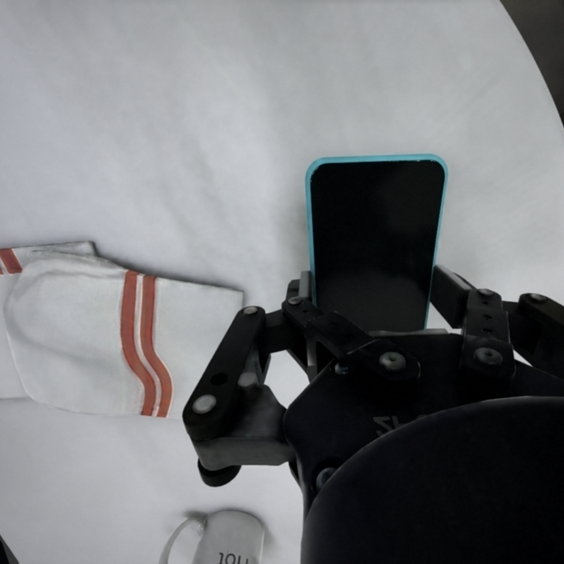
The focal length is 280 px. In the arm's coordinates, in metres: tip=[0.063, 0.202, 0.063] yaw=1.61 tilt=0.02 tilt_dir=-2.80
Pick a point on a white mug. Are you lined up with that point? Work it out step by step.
White mug: at (241, 536)
Going straight down, the gripper lands at: (354, 250)
Offset right in the image: about -0.138 m
Offset up in the image: about -0.351 m
Image right, in the arm's axes = (cos(yaw), sin(yaw)) = (cos(1.61), sin(1.61)) = (-0.039, 0.999)
Image up, in the arm's axes = (-sin(yaw), cos(yaw)) = (-0.999, -0.039)
Move = offset right * image right + offset up * image up = -0.138 * (-0.039, 0.999) + (-0.351) * (-0.999, -0.039) = (0.356, -0.124) m
Goal = tip + move = (0.063, 0.202) + (0.356, -0.124) = (0.419, 0.078) m
Distance to move = sqrt(0.356^2 + (-0.124)^2) = 0.377 m
Lined up (within 0.02 m)? 0.377 >= 0.02, so no
